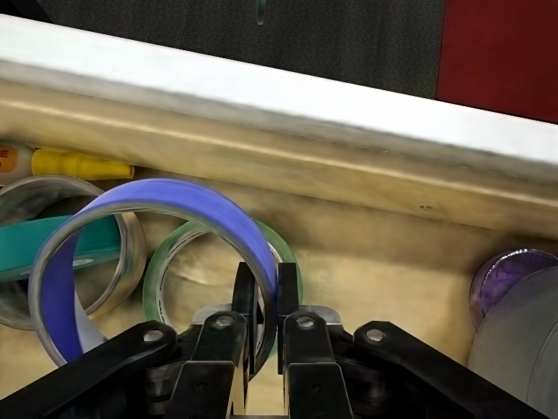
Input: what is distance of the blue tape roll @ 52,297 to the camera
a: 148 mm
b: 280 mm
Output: a
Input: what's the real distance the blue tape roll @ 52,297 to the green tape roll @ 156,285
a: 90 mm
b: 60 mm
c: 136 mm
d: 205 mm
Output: a
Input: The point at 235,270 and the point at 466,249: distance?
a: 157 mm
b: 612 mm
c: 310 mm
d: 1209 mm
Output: a
